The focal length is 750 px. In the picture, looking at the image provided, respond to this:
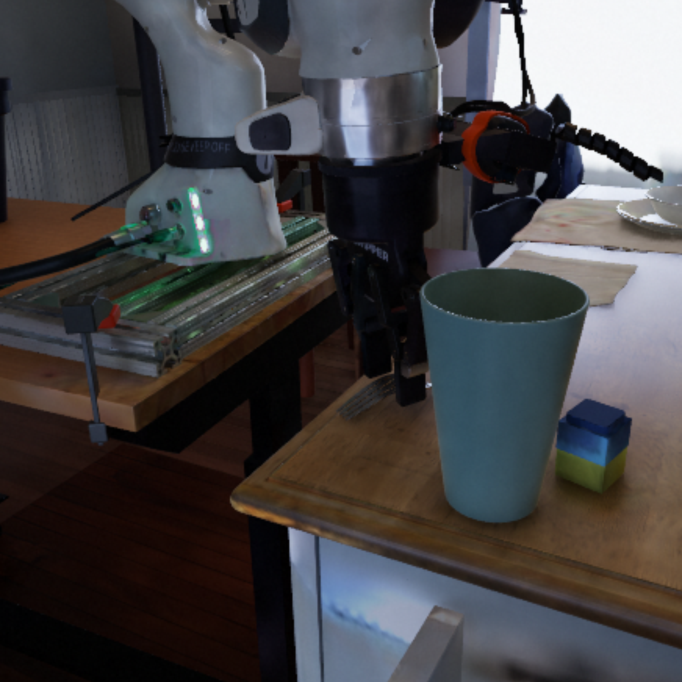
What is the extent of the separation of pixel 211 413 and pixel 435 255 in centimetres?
175.6

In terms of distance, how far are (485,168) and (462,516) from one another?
0.218m

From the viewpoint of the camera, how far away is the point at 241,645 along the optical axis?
1.554 metres

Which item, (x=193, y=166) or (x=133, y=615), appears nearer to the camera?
(x=193, y=166)

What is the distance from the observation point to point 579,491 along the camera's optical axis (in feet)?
1.479

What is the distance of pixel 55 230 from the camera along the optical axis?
1255mm

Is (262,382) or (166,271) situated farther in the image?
(166,271)

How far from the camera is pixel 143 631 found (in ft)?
5.248

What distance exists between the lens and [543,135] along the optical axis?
6.010 ft

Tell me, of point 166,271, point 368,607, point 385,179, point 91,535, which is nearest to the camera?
point 385,179

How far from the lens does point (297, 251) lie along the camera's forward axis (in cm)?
97.7

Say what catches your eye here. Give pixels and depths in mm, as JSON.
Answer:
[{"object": "dish towel", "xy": [562, 218], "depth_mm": 1054}, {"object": "silver fork", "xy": [384, 380], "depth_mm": 556}, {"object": "teal cup", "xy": [488, 366], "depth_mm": 374}, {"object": "blue yellow toy block", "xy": [588, 424], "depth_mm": 441}, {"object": "white plate", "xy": [649, 216], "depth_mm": 1035}]

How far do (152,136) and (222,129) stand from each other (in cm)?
48.1

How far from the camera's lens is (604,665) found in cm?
42.1

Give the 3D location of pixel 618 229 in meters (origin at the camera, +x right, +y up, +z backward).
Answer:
(0.373, 0.150, -0.992)

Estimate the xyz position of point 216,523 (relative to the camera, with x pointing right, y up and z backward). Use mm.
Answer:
(-314, -459, -1928)

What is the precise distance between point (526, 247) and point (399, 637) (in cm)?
57.6

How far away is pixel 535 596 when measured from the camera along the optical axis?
1.283 feet
